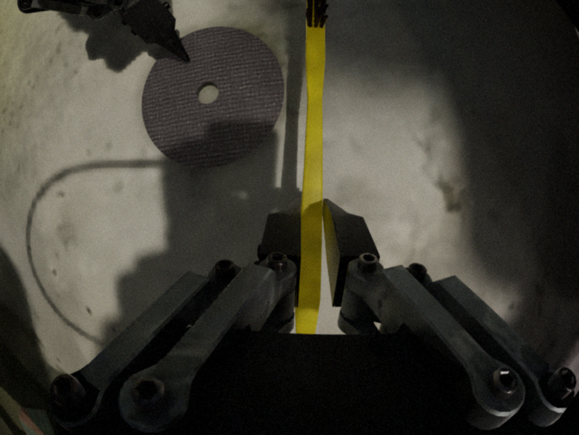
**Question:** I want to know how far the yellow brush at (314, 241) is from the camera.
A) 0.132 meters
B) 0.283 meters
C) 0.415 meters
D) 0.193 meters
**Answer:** A

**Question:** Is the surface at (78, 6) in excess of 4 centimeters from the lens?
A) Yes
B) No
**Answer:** A

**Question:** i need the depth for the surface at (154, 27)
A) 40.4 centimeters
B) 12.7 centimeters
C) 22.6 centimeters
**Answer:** B

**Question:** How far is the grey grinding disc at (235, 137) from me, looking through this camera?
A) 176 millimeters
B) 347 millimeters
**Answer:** A

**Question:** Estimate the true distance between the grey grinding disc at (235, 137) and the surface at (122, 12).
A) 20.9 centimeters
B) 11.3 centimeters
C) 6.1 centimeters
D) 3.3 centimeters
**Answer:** B

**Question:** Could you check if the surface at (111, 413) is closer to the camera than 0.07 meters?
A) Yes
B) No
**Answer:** A

